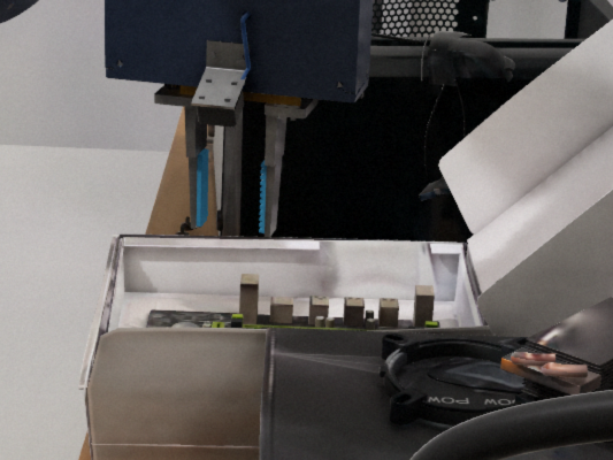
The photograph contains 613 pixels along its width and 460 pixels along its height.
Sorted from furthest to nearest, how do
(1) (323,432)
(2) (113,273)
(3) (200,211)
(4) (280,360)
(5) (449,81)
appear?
(5) (449,81) → (2) (113,273) → (3) (200,211) → (4) (280,360) → (1) (323,432)

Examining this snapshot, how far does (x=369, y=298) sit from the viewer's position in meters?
1.347

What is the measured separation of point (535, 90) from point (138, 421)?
0.403m

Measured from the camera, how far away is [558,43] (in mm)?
1437

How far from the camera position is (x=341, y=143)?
1.383 m

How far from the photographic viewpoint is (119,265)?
128.9cm

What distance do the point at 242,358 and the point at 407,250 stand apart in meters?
0.288

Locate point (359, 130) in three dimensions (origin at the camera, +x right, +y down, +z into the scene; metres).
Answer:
(0.041, -0.077, 1.381)

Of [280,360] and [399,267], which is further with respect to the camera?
[399,267]

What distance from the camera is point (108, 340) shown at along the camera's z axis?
1.070m

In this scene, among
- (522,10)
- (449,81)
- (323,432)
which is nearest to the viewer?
(323,432)

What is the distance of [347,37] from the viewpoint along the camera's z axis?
3.527 feet

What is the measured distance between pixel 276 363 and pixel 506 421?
0.474m

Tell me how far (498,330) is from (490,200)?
10.03 inches

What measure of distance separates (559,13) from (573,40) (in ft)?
2.351

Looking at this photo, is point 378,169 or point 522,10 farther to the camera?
point 522,10

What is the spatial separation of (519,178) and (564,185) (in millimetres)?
46

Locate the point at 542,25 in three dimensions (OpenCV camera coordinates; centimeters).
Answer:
(30.0, -25.9, 228.2)

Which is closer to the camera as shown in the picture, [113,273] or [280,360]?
[280,360]

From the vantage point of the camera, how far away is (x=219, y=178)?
151.1 centimetres

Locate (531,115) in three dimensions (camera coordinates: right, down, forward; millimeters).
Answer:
(164, -83, 1310)

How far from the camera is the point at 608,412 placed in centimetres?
52.7

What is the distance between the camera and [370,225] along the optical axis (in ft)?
4.624
